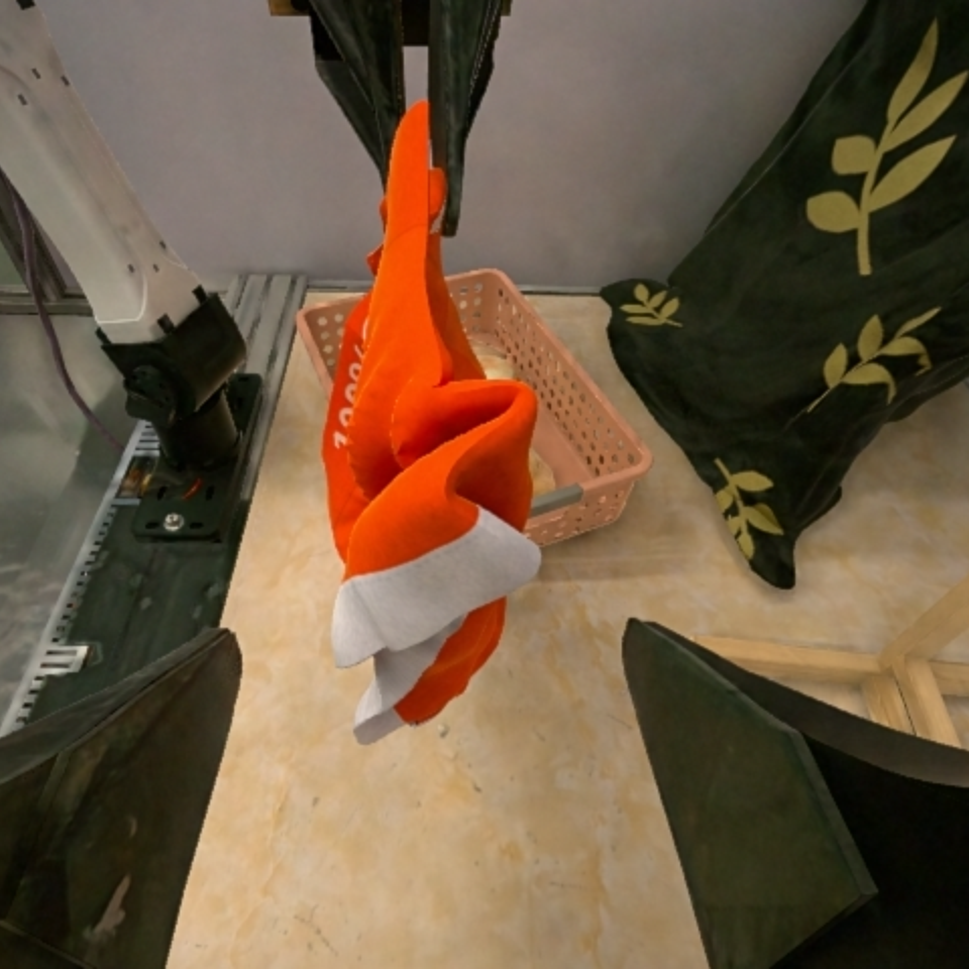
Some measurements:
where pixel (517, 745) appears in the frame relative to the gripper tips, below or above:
below
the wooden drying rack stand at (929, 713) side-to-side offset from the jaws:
30 cm to the right
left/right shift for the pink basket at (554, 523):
9 cm to the right
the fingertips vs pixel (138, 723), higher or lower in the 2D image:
higher
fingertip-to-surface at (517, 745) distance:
33 cm
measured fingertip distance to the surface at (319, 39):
19 cm
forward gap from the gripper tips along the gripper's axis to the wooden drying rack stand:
9 cm
